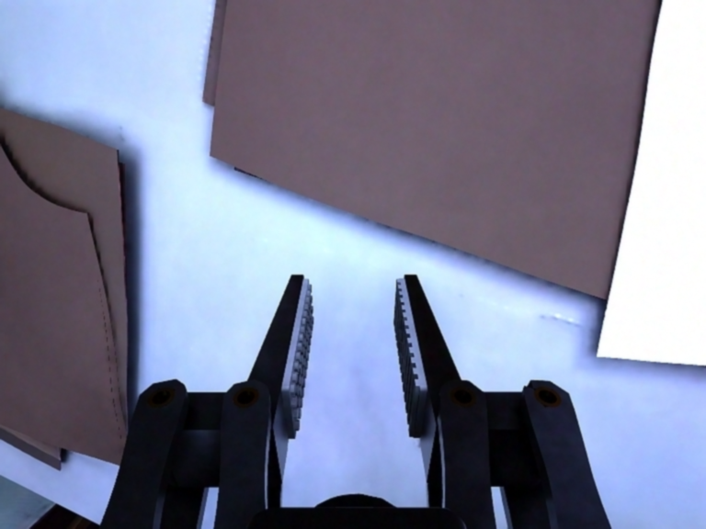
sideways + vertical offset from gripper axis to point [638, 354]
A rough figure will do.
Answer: Right: 17 cm and down: 7 cm
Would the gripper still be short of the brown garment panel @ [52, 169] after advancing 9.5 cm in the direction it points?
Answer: Yes
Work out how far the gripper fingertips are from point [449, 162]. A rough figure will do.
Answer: 12 cm
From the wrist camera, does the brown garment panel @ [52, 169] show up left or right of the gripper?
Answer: Left
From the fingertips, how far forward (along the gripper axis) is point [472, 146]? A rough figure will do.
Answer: 10 cm
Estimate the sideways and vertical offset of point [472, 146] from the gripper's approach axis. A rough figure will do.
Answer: Right: 7 cm and up: 4 cm
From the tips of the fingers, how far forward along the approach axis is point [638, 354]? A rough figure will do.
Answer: 5 cm
